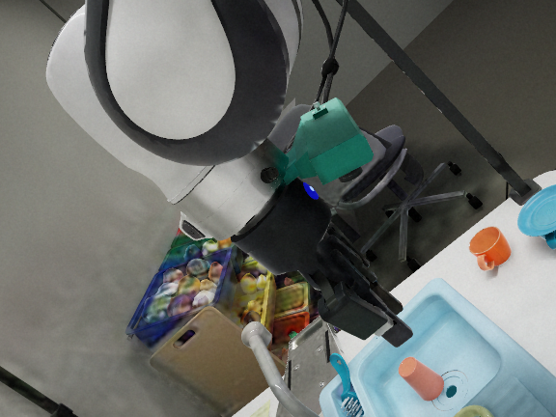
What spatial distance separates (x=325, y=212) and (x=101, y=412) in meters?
1.207

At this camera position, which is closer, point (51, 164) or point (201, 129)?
point (201, 129)

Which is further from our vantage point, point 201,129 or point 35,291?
point 35,291

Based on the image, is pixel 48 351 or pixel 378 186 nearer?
pixel 48 351

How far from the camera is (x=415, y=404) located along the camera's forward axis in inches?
26.58

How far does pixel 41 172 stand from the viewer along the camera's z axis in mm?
1851

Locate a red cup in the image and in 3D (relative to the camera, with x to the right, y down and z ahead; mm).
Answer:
(431, 385), at (207, 238, 651)

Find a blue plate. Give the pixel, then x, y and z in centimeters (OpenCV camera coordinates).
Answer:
(536, 223), at (38.9, 2.2, 72.8)

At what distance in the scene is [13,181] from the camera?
1.704 metres

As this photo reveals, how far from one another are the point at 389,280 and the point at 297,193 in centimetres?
202.3

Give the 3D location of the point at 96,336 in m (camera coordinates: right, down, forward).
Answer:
(-0.556, 0.391, 1.496)

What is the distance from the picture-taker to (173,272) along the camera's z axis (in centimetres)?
177.0

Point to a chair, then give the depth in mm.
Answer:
(343, 192), 2229 mm

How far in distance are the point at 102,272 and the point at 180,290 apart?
0.983 feet

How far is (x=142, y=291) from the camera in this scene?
1796 millimetres

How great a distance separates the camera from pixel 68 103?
13.05 inches

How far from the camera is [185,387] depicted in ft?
5.115

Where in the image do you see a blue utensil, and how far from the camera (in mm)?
[350,403], 707 mm

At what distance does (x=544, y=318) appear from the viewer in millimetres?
655

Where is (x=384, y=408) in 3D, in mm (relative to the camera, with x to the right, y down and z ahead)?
(153, 287, 696)

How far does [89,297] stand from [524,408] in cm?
140.4

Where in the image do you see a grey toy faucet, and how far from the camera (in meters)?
(257, 334), 0.622 meters

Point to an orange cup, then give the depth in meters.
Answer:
(485,243), 0.826 meters
